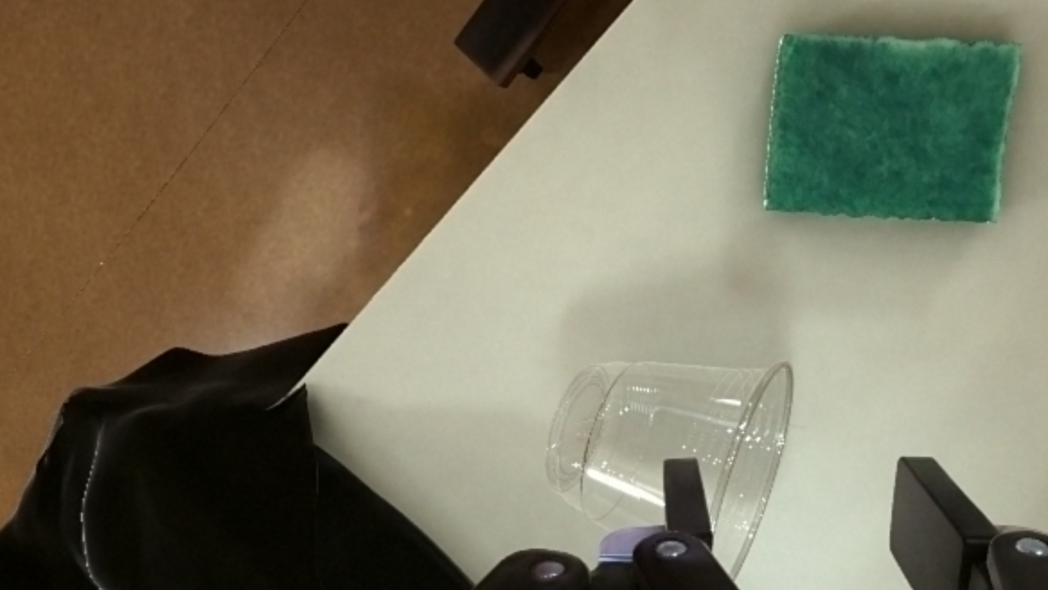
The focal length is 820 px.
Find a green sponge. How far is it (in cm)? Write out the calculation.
Location: (899, 107)
Edge pixels: (771, 120), (1006, 133)
Apparent span = sqrt((1006 - 771)^2 + (133 - 120)^2) = 235 px
Physical span: about 8.1 cm
Distance from the camera = focal length * physical span / apparent span = 820 * 8.1 / 235 = 28.3 cm
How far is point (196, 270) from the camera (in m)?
1.21
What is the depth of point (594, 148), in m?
0.33
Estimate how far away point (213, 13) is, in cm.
109.8
